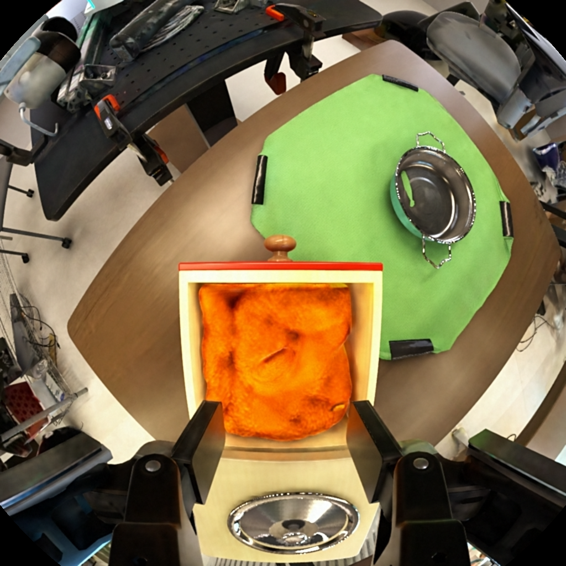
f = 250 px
Is the robot's tool lined up with the spot at (332, 337), allowing 0.02 m of error? No.
Is the robot's tool lined up with the spot at (242, 479), allowing 0.04 m of error? No.
does the black handheld controller fall within 0.7 m of gripper tips Yes.
How far in front of the end effector tip, along its axis, is the spot at (271, 210) (metres)? Roughly is fine. Digits only. 0.14
